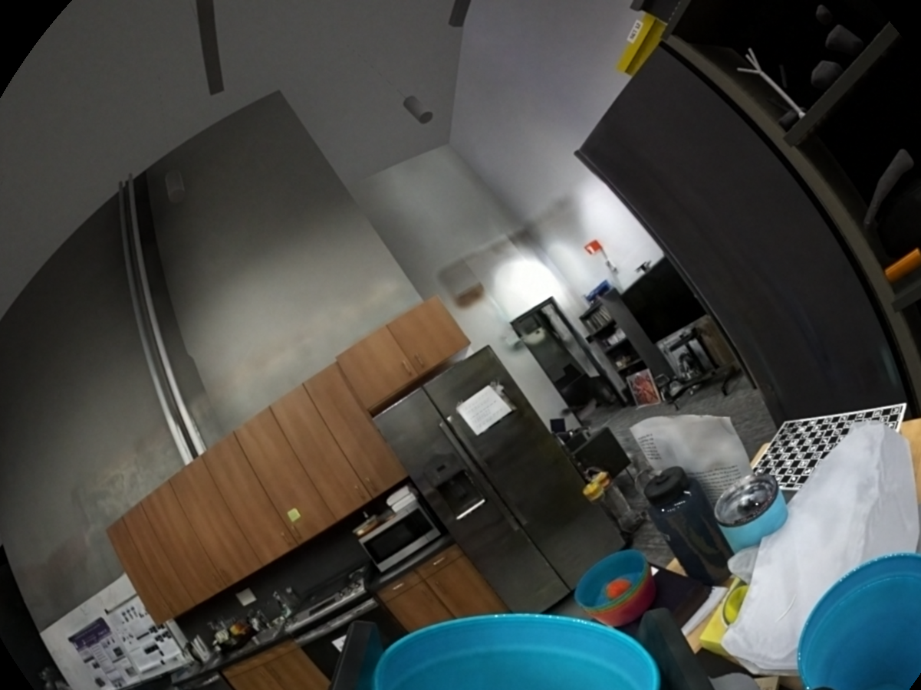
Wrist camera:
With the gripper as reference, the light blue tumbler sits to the right.
